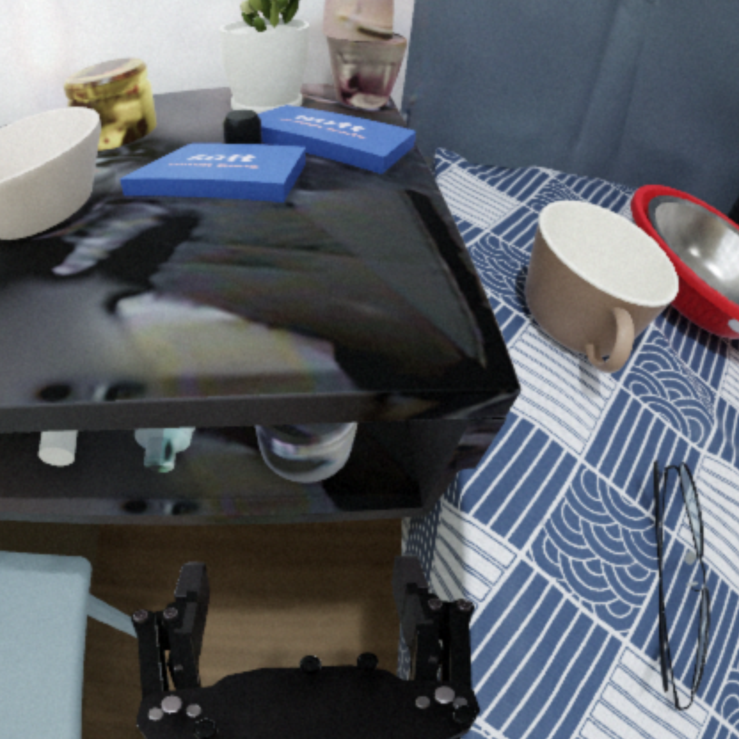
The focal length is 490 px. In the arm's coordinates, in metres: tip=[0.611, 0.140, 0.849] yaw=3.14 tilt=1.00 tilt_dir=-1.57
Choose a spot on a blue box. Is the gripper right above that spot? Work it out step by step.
Blue box: at (375, 155)
Where the gripper would land: (301, 673)
Error right in the picture ≈ 0.055 m
Error up in the picture ≈ 0.235 m
Picture right, in the arm's axes = (cos(yaw), sin(yaw)) = (cos(3.14), sin(3.14)) = (-1.000, 0.002)
Picture up, in the arm's axes = (-sin(yaw), cos(yaw)) = (-0.002, -1.000)
Move = error right × picture right + error up × picture up = 0.055 × (-1.000, 0.002) + 0.235 × (-0.002, -1.000) = (-0.055, -0.235) m
New position = tip + move = (0.611, 0.140) + (-0.055, -0.235) = (0.556, -0.095) m
Distance to move = √((-0.055)² + (-0.235)²) = 0.241 m
Lined up (within 0.02 m)? 0.241 ≥ 0.02, so no
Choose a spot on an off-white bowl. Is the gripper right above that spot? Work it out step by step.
Off-white bowl: at (45, 164)
Where the gripper would land: (301, 673)
Error right in the picture ≈ -0.130 m
Error up in the picture ≈ 0.187 m
Picture right, in the arm's axes = (cos(yaw), sin(yaw)) = (cos(3.14), sin(3.14)) = (-1.000, 0.002)
Picture up, in the arm's axes = (-sin(yaw), cos(yaw)) = (-0.002, -1.000)
Move = error right × picture right + error up × picture up = -0.130 × (-1.000, 0.002) + 0.187 × (-0.002, -1.000) = (0.130, -0.187) m
New position = tip + move = (0.611, 0.140) + (0.130, -0.187) = (0.741, -0.047) m
Distance to move = √(0.130² + (-0.187)²) = 0.228 m
Lined up (within 0.02 m)? 0.228 ≥ 0.02, so no
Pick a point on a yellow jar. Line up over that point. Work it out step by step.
Yellow jar: at (125, 82)
Where the gripper would land: (301, 673)
Error right in the picture ≈ -0.115 m
Error up in the picture ≈ 0.307 m
Picture right, in the arm's axes = (cos(yaw), sin(yaw)) = (cos(3.14), sin(3.14)) = (-1.000, 0.002)
Picture up, in the arm's axes = (-sin(yaw), cos(yaw)) = (-0.002, -1.000)
Move = error right × picture right + error up × picture up = -0.115 × (-1.000, 0.002) + 0.307 × (-0.002, -1.000) = (0.114, -0.307) m
New position = tip + move = (0.611, 0.140) + (0.114, -0.307) = (0.725, -0.167) m
Distance to move = √(0.114² + (-0.307)²) = 0.327 m
Lined up before the move (within 0.02 m)? 0.327 ≥ 0.02, so no
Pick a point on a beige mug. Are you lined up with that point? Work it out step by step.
Beige mug: at (606, 283)
Where the gripper would land: (301, 673)
Error right in the picture ≈ 0.239 m
Error up in the picture ≈ 0.199 m
Picture right, in the arm's axes = (cos(yaw), sin(yaw)) = (cos(3.14), sin(3.14)) = (-1.000, 0.002)
Picture up, in the arm's axes = (-sin(yaw), cos(yaw)) = (-0.002, -1.000)
Move = error right × picture right + error up × picture up = 0.239 × (-1.000, 0.002) + 0.199 × (-0.002, -1.000) = (-0.239, -0.199) m
New position = tip + move = (0.611, 0.140) + (-0.239, -0.199) = (0.372, -0.059) m
Distance to move = √((-0.239)² + (-0.199)²) = 0.311 m
Lined up (within 0.02 m)? 0.311 ≥ 0.02, so no
